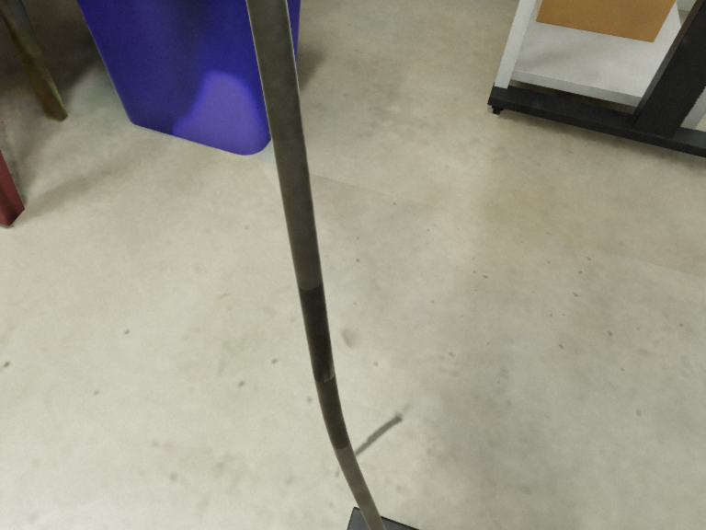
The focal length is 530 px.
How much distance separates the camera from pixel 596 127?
112.7 centimetres

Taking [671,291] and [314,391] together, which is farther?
[671,291]

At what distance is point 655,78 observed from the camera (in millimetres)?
1048

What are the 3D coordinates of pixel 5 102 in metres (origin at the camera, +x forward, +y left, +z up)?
(1.110, 0.728, 0.341)

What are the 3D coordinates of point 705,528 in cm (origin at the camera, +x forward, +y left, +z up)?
(67.8, -45.2, -33.8)

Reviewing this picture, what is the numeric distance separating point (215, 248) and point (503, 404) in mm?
527

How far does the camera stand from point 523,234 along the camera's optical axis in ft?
3.208

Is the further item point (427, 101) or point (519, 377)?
point (427, 101)

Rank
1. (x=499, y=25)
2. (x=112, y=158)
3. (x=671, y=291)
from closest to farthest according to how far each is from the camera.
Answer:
1. (x=671, y=291)
2. (x=112, y=158)
3. (x=499, y=25)

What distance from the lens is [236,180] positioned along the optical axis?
1013mm

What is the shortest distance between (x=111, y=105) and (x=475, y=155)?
78.0 cm

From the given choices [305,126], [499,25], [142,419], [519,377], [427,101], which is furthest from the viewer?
[499,25]

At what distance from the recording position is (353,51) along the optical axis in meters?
1.327

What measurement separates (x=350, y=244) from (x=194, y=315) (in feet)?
0.952

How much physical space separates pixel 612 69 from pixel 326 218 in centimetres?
75.0

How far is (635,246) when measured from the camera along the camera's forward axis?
3.211 feet

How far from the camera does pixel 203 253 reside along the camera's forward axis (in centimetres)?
89.8

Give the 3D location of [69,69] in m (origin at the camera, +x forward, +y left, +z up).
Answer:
(1.198, 0.642, 0.443)

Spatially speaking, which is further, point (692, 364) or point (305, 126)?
point (305, 126)

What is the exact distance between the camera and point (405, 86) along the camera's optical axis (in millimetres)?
1248

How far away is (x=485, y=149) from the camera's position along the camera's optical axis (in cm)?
112.4

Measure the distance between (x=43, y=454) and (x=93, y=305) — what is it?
0.748 ft

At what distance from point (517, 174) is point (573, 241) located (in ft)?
0.625
